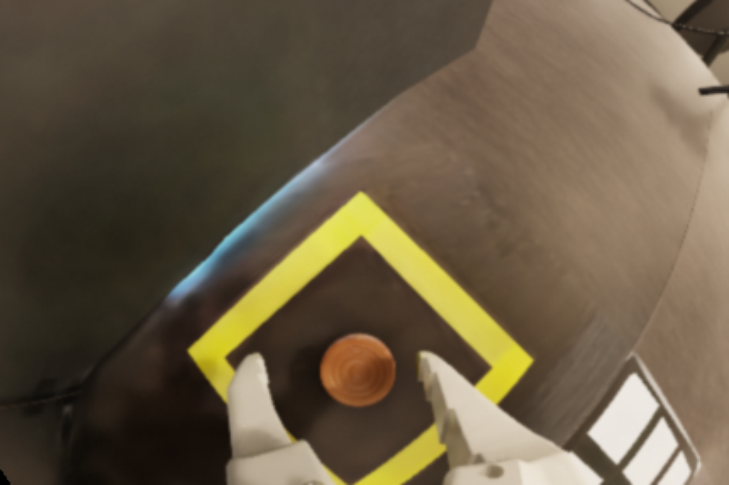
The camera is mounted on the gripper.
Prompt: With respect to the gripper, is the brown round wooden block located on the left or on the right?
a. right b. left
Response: b

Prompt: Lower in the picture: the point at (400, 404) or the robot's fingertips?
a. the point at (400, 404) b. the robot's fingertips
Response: a

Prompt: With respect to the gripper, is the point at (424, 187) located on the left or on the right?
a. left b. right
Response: b

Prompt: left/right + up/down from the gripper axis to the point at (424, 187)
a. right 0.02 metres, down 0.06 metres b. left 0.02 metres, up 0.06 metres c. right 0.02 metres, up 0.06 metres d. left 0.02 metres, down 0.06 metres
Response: c

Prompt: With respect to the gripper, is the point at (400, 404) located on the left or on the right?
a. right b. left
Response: a

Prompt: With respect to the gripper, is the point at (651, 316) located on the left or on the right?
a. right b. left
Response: a

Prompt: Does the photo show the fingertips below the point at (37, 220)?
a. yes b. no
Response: a

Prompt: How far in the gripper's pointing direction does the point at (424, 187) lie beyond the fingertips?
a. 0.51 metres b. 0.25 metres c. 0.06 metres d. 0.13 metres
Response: c

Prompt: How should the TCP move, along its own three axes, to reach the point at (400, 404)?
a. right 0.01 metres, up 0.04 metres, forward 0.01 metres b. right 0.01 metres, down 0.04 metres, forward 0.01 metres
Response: b

